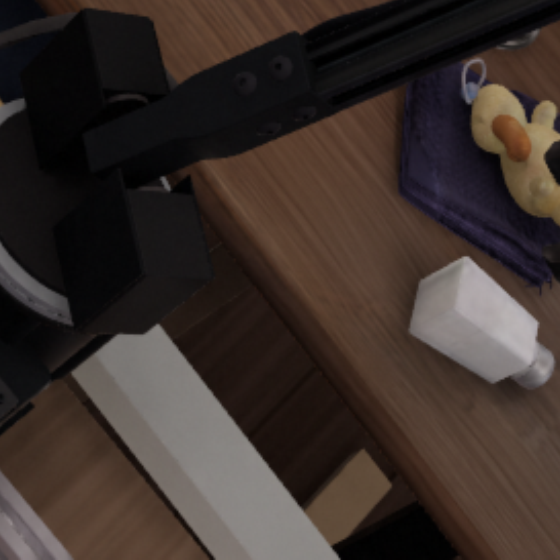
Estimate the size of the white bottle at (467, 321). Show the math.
Real span ≈ 7.8 cm
Edges: (422, 279), (538, 387)
Span in the image = sqrt((538 - 422)^2 + (387 - 279)^2) = 158 px
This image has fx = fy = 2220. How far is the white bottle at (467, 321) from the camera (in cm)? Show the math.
Depth = focal length * real span / span in the image = 2220 * 7.8 / 158 = 109.6 cm
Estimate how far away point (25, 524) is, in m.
0.868
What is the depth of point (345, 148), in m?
1.095
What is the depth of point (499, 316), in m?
1.065
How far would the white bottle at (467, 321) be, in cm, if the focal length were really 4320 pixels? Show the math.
Depth = focal length * real span / span in the image = 4320 * 7.8 / 158 = 213.3 cm
